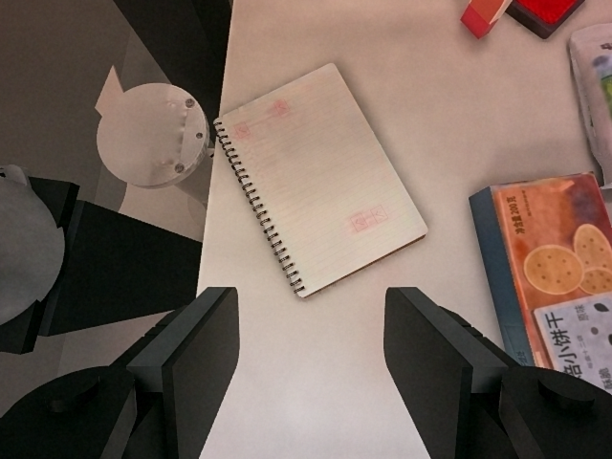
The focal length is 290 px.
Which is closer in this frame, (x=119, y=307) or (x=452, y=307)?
(x=452, y=307)

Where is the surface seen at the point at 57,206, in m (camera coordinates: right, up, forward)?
(-0.253, 0.024, 0.300)

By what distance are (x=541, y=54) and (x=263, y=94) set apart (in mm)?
319

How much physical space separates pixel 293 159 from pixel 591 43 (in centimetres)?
34.1

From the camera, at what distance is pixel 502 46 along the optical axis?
337 mm

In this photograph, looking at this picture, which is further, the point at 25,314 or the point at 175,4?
the point at 175,4

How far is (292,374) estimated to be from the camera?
279mm

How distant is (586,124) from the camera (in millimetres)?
314

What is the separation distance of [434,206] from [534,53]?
218mm

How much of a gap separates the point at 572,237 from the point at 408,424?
0.222 meters

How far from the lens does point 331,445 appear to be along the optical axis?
0.880 ft

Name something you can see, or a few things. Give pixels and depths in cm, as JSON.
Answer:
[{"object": "white spiral notebook", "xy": [300, 193], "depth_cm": 30.0}]

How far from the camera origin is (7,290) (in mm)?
258

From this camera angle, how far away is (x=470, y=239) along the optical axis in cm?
29.9

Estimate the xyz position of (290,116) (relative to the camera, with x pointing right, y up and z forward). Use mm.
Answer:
(-17, 121, 315)

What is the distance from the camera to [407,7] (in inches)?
13.68

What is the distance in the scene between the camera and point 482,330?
28.4 centimetres

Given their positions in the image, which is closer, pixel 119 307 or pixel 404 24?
pixel 404 24
